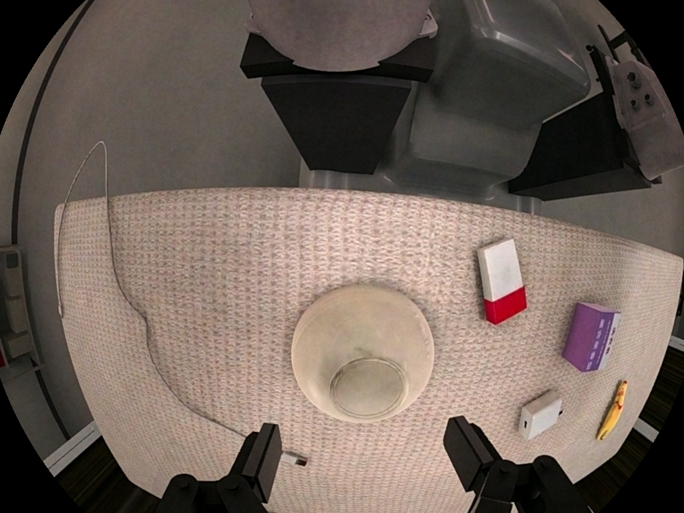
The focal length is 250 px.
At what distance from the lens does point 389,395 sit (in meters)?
0.147

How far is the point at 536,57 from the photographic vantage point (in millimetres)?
154

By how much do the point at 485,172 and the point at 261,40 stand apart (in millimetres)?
420

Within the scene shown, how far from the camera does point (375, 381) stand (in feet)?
0.481

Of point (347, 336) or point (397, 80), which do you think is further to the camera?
point (397, 80)

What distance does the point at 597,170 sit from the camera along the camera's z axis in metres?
0.241

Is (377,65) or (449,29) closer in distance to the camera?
(377,65)

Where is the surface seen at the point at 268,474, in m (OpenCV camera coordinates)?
(-0.031, 0.092, 0.074)

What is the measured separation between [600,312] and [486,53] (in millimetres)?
300

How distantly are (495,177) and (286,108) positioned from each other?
15.90 inches

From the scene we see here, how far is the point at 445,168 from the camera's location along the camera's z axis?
0.420 meters

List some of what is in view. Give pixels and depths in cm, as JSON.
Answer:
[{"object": "white charger", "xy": [529, 426], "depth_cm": 18.8}, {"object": "purple soap package", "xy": [592, 346], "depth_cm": 15.5}]

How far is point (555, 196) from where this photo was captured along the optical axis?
0.447m

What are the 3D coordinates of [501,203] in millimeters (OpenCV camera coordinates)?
(404, -135, 536)

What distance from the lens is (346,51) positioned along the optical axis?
148 millimetres

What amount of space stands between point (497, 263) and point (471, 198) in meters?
0.421

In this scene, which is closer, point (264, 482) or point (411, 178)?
point (264, 482)

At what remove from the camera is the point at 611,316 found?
152mm
